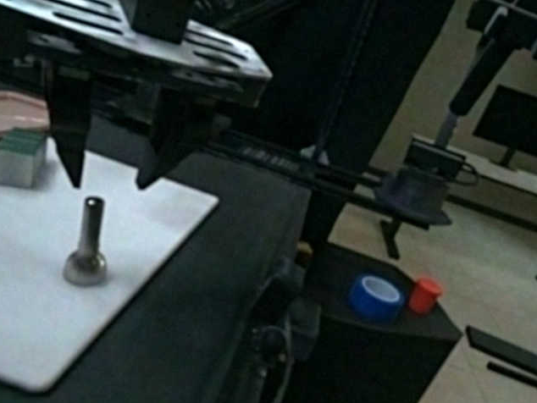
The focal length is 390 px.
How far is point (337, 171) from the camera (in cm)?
89.7
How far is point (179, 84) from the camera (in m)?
0.23
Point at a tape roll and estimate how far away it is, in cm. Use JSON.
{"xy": [369, 288], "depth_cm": 85.2}
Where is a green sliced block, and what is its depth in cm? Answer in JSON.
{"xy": [13, 171], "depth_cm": 39.9}
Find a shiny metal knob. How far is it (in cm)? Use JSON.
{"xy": [90, 260], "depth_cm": 30.3}
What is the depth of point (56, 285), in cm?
29.8
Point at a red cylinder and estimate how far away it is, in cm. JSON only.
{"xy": [423, 301], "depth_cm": 85.0}
